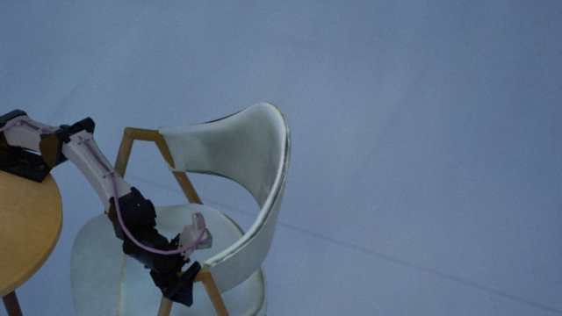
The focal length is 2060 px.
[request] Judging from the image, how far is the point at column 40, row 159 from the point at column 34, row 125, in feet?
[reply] 0.8 ft
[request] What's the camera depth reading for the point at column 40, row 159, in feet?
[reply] 15.3 ft
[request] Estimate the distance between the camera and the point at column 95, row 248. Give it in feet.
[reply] 15.5 ft
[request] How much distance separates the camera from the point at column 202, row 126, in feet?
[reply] 15.5 ft
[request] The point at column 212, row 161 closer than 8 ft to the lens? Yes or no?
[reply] no
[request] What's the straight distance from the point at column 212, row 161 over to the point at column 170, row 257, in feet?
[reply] 2.0 ft
